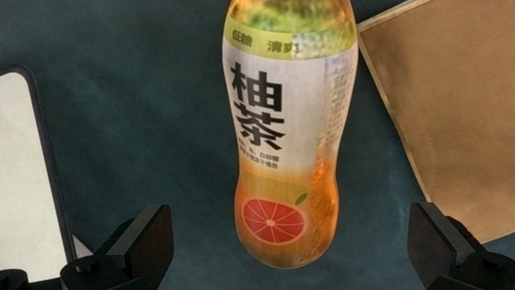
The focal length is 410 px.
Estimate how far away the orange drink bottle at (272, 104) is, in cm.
20.3
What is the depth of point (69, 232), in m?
0.201
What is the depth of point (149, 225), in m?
0.125
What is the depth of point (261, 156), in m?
0.211
